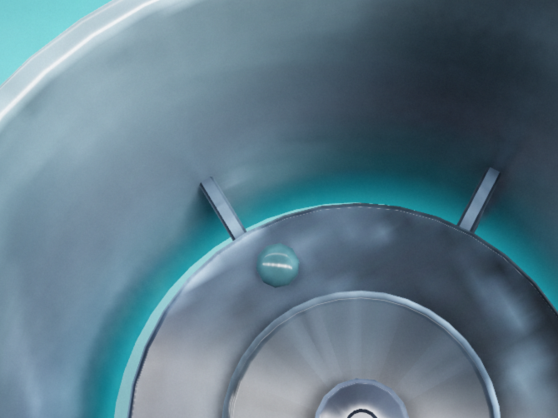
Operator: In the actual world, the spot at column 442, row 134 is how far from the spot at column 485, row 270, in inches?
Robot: 0.4 inches
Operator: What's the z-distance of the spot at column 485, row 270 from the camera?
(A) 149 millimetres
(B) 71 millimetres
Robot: B
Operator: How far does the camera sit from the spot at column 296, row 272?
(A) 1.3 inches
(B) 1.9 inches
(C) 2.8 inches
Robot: C
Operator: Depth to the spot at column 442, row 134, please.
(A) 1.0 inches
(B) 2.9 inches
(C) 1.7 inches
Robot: B
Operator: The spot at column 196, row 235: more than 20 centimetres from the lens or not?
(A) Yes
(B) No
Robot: B
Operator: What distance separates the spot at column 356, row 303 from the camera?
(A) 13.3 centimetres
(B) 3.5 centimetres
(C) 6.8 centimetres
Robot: C
